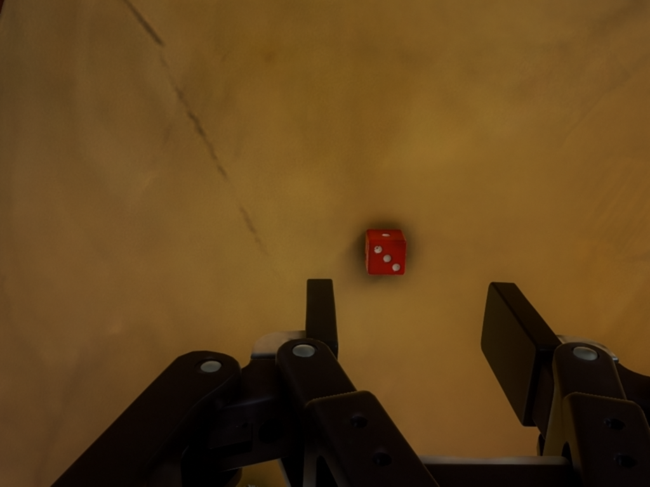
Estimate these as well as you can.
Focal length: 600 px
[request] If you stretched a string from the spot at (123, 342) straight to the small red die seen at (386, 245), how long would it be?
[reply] 12.0 centimeters
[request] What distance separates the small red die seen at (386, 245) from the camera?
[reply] 22.7 centimeters
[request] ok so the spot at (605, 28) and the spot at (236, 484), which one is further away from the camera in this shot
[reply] The spot at (605, 28)
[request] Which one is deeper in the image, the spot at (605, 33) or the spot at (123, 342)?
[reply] The spot at (123, 342)
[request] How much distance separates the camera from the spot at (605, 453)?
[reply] 8.9 centimeters
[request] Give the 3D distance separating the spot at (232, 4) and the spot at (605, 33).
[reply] 13.4 centimeters
